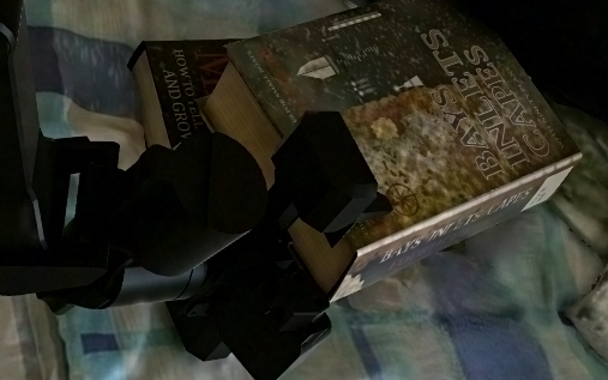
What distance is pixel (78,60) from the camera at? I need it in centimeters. 97.5 cm.
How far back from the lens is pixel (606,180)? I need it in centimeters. 111.6 cm.
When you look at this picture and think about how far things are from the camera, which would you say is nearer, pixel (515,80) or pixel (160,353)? Pixel (160,353).
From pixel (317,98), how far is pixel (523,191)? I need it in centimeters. 17.4 cm.
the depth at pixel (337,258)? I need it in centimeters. 88.3 cm.
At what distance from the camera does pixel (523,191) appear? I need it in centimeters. 99.3 cm.
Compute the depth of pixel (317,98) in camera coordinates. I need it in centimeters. 91.3 cm.
